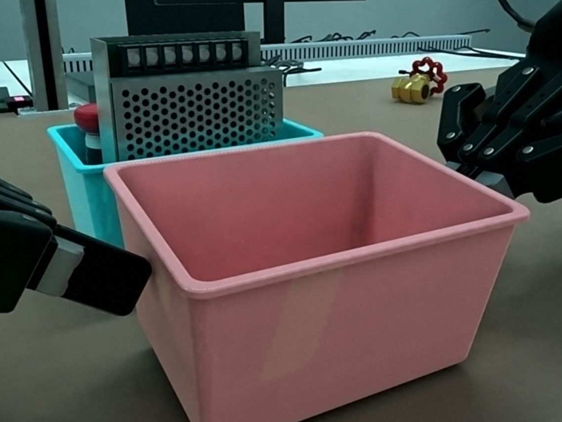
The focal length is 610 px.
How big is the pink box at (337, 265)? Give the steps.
Real span ≈ 15.9 cm
Edges: (137, 314), (529, 218)
Span in pixels = √((529 − 137)² + (314 − 218)²) = 404 px
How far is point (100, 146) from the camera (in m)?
0.372
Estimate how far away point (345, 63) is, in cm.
141.4
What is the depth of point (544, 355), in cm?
27.9
